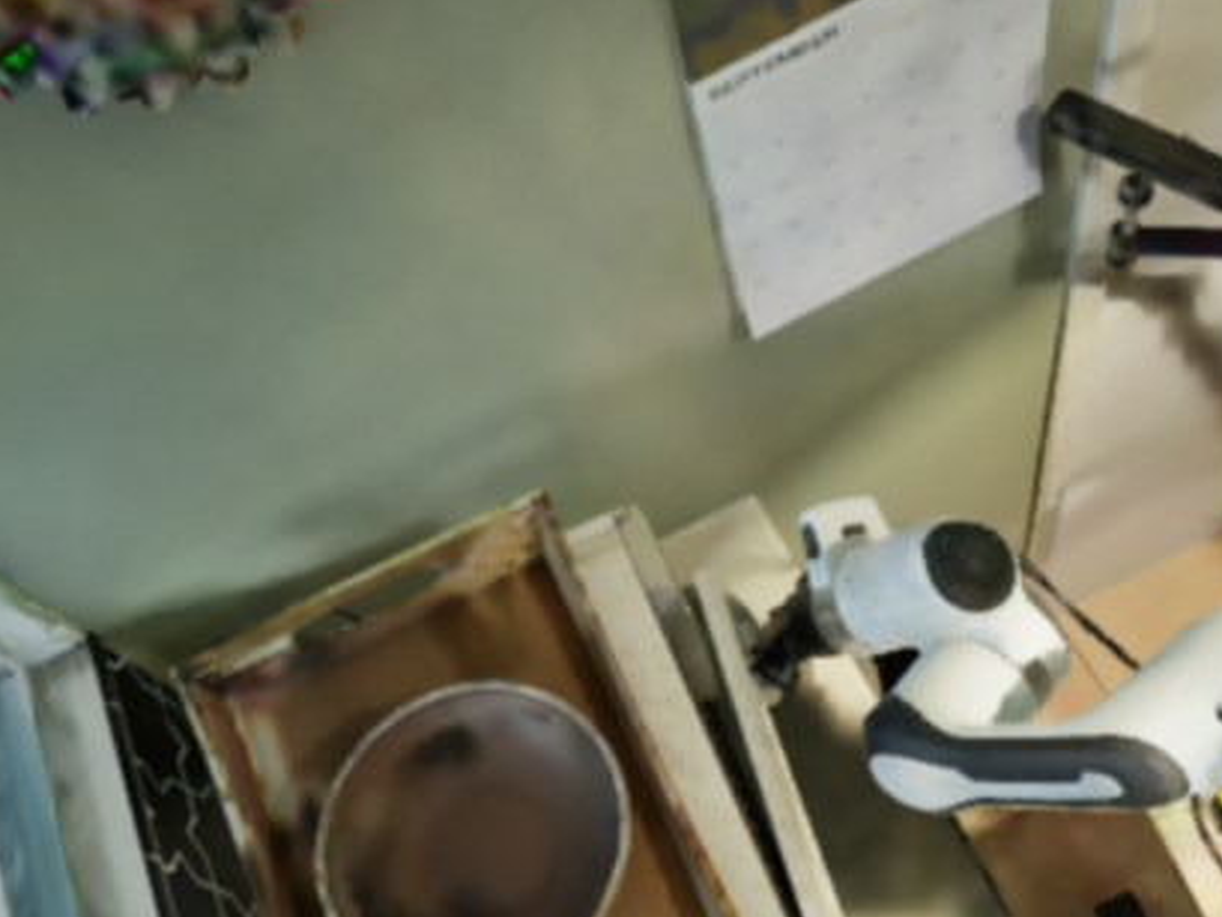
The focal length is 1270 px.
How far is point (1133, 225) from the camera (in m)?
1.109
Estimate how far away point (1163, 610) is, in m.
2.271
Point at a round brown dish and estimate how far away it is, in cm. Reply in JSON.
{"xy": [452, 816], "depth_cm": 103.5}
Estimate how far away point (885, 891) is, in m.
1.256
